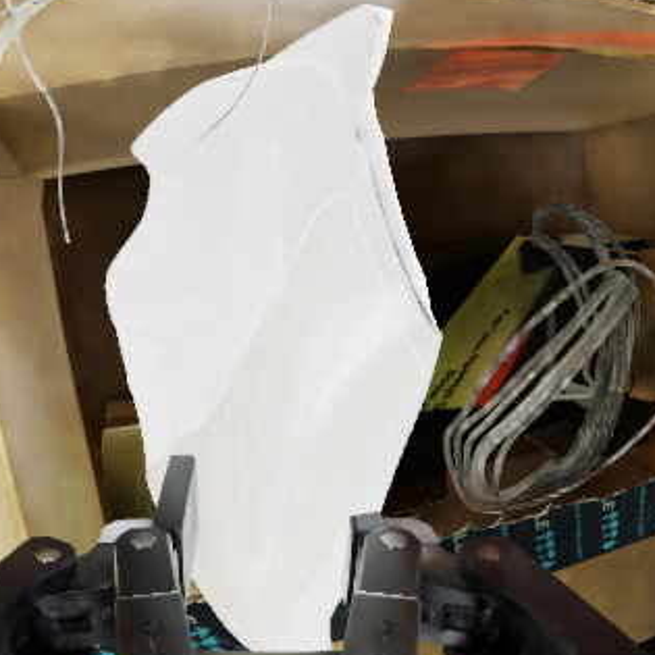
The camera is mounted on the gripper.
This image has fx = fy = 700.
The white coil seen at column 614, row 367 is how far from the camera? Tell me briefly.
The white coil seen at column 614, row 367 sits about 33.7 cm away.
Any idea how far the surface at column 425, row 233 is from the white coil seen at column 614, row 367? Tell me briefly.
Approximately 16.9 cm.
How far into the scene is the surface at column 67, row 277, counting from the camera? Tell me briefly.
The depth is 40.5 cm.
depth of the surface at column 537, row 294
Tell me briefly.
Approximately 33.9 cm.
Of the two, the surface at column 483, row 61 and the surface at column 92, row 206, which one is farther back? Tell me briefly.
The surface at column 92, row 206 is more distant.
